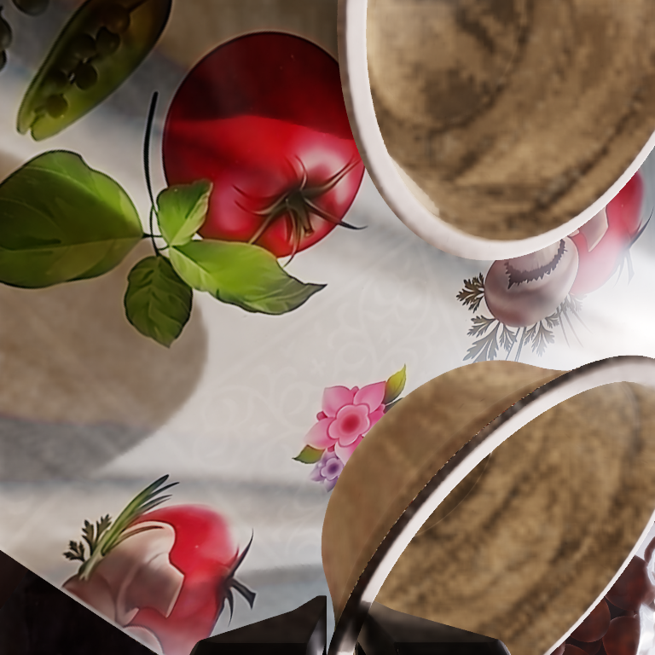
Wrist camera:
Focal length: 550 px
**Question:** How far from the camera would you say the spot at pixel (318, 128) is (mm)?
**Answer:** Estimated at 184 millimeters.

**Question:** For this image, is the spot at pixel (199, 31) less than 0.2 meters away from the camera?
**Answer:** Yep

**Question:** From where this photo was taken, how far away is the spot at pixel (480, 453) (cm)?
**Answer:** Somewhere near 11.8 centimeters.

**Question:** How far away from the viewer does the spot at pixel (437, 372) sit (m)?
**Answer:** The camera is 0.254 meters from the spot at pixel (437, 372).

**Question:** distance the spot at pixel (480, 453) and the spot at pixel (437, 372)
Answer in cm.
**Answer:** The distance is about 13.7 centimeters.

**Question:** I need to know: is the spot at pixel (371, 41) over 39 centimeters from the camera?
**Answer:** Nope

